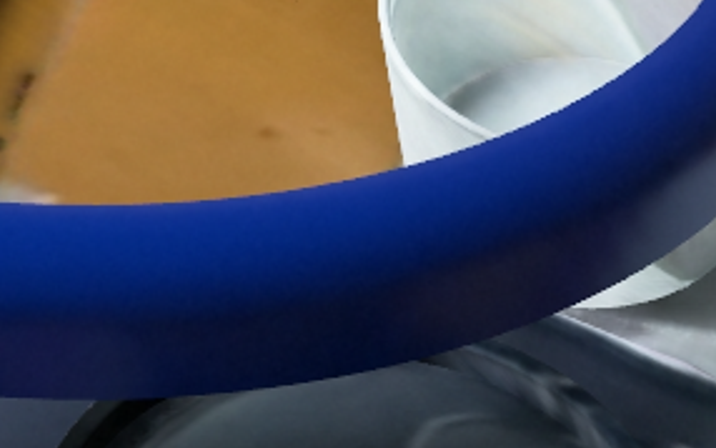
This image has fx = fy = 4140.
- less depth (the spot at pixel (116, 113) vs the spot at pixel (26, 236)): spot at pixel (26, 236)
- measured distance the spot at pixel (21, 146) to the spot at pixel (289, 404) (mm): 84
- distance the spot at pixel (116, 113) to the spot at pixel (78, 444) (mm): 92
- which farther the spot at pixel (269, 246) vs the spot at pixel (21, 146): spot at pixel (21, 146)
- the spot at pixel (289, 404) depth (from camera) (mm): 607
- 3D dist the spot at pixel (26, 236) to the spot at pixel (163, 256) (mm): 19
- the spot at pixel (78, 444) depth from viewpoint (mm): 595
